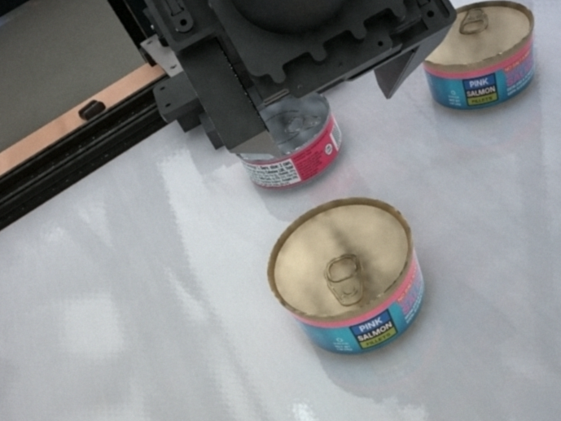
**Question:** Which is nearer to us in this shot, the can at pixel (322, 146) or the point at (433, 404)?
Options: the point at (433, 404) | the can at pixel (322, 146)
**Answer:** the point at (433, 404)

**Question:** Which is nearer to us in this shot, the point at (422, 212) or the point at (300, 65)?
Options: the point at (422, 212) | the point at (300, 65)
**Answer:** the point at (300, 65)

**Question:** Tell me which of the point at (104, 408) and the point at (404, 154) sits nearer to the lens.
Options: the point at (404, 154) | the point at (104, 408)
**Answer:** the point at (104, 408)

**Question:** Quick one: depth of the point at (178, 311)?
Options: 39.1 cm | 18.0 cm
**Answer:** 39.1 cm

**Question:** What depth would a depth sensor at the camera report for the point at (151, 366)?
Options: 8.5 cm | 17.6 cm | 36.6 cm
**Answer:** 36.6 cm

